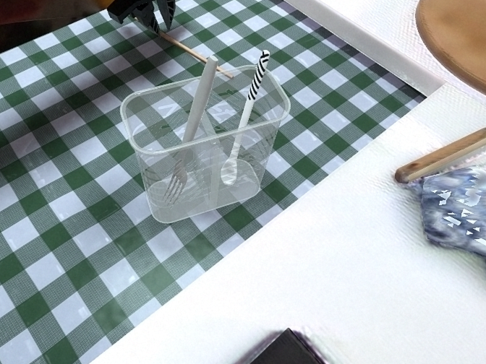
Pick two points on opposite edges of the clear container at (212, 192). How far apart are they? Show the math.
Actual size ≈ 14.6 cm
Edge pixels: (138, 162), (287, 115)
Size in the image = sqrt((287 - 138)^2 + (162 - 115)^2) = 156 px
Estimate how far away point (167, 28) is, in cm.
66.9
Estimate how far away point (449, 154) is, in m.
0.458
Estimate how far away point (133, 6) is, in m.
0.559
